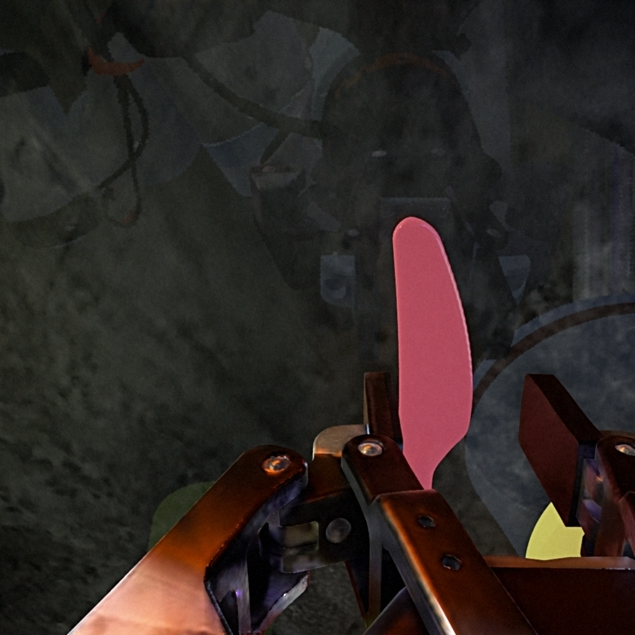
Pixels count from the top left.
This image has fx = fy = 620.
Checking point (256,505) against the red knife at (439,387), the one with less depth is point (256,505).
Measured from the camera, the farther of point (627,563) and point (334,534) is point (334,534).
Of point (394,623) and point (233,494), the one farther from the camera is point (233,494).
